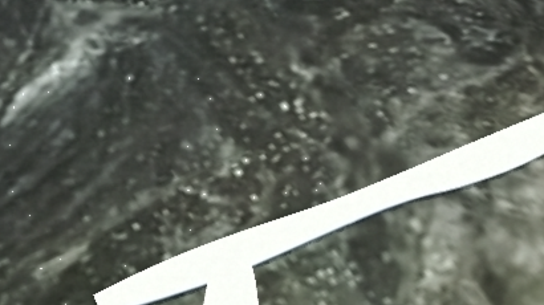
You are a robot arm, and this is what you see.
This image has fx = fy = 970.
> Of pixel (234,283) and pixel (189,96), which sits deeper in the scene?
pixel (189,96)
> Depth reading at the white plastic utensil located at (288,238), in mm?
303 millimetres
> Pixel (435,245) — depth, in mm?
309 millimetres
> For this image, determine the depth of pixel (174,134). Measure in mm.
333 millimetres
> Depth of pixel (143,228) from the viewer, in mm?
308 millimetres
> Is pixel (392,143) less than 600 millimetres out from the lens?
yes
> Estimate the distance between the camera and pixel (296,253). Measure in mm.
305 millimetres
> Next, the distance between the white plastic utensil located at (288,238) and pixel (392,143). Measure in mm.
56 millimetres
